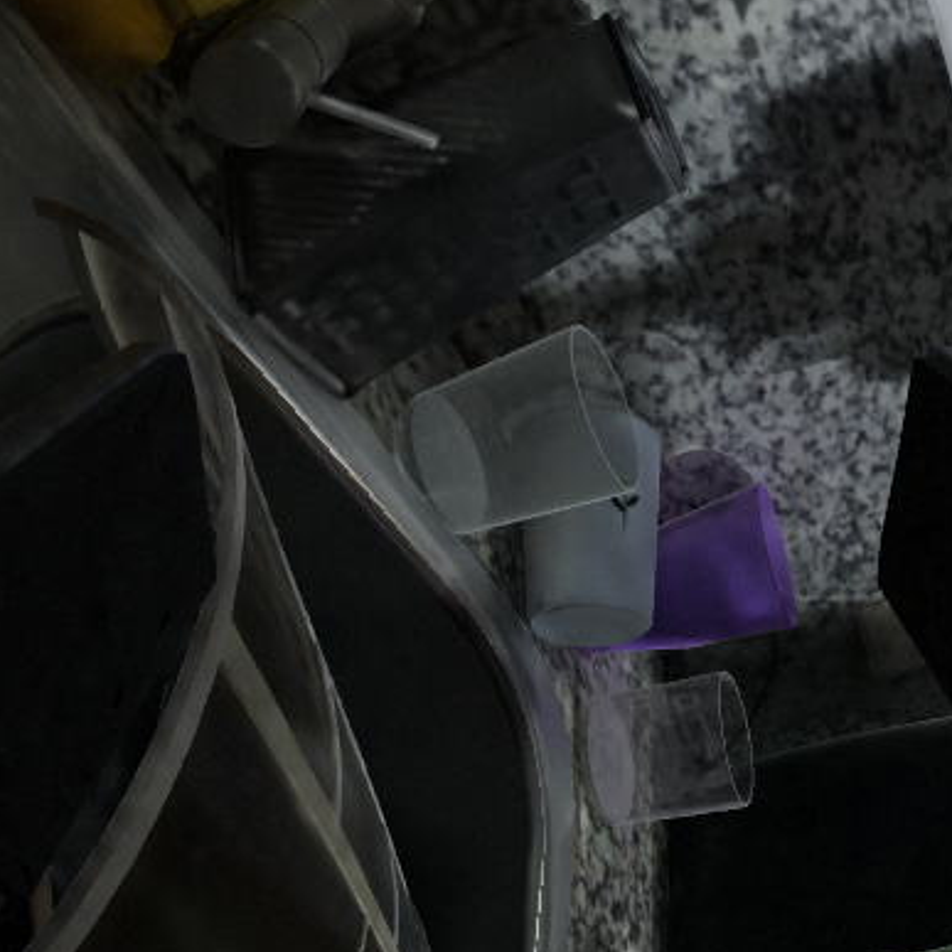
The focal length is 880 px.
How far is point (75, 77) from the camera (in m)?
0.28
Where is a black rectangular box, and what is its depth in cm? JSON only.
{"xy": [562, 146], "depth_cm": 30.2}
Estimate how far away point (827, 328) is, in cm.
47.0
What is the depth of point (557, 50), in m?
0.31
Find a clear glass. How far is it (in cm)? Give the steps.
Pixel: (463, 434)
Endpoints: (493, 361), (543, 513)
Size in pixels = sqrt((543 - 493)^2 + (513 - 361)^2) = 160 px
Actual size ≈ 7.4 cm
Depth = focal length * actual size / size in pixels = 880 * 7.4 / 160 = 40.7 cm
